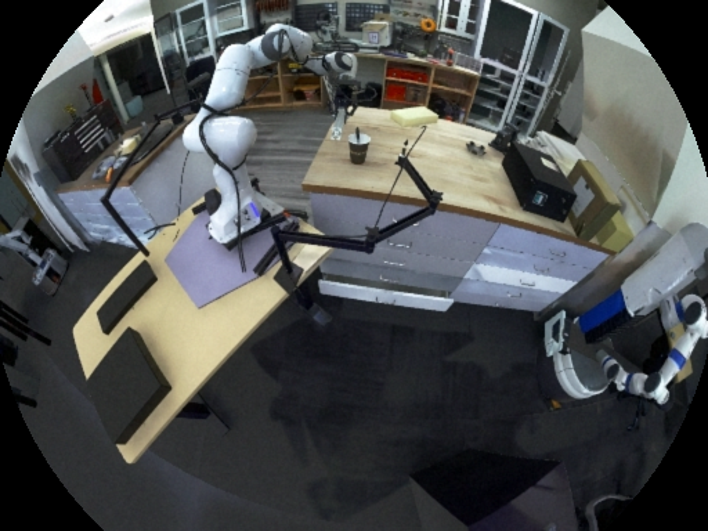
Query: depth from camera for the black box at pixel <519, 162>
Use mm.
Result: 876
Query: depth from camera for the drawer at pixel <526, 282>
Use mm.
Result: 1175
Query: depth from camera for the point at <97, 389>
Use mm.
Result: 441
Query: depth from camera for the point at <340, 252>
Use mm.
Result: 1224
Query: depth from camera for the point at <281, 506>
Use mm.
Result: 878
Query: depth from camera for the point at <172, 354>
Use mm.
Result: 613
